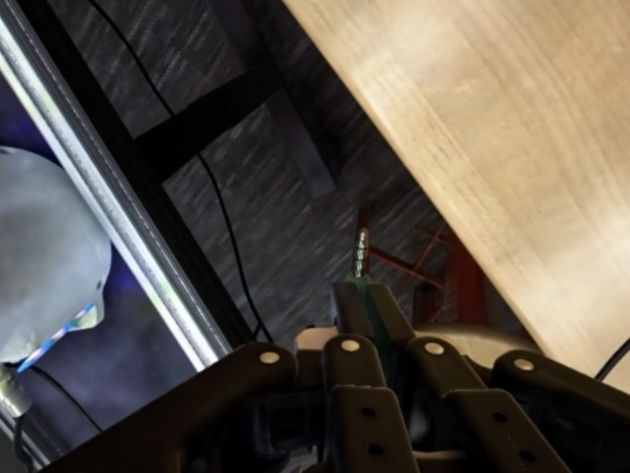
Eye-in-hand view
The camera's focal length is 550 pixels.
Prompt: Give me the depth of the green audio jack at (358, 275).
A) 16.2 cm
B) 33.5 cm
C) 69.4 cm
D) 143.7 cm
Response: A) 16.2 cm

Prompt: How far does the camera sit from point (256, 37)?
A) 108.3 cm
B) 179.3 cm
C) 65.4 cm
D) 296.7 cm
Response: A) 108.3 cm

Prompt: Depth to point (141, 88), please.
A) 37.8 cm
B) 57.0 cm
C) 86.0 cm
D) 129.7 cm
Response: D) 129.7 cm

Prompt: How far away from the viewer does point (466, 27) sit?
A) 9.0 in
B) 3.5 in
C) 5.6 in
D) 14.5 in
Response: A) 9.0 in

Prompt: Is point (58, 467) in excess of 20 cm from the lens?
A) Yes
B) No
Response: B) No

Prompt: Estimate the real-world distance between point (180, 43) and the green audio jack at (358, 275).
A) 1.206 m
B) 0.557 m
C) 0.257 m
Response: A) 1.206 m

